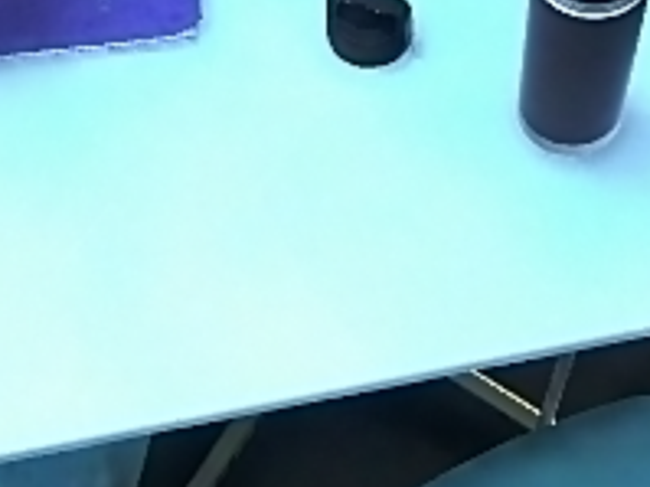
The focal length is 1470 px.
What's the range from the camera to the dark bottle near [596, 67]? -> 110.5 centimeters
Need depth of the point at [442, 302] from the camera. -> 117.7 centimeters
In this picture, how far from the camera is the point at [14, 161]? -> 125.7 centimeters
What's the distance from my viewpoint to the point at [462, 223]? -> 120.6 centimeters
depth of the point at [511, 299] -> 117.5 centimeters
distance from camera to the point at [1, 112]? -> 128.0 centimeters
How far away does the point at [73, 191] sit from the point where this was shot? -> 124.1 centimeters
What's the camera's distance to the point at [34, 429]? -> 115.0 centimeters
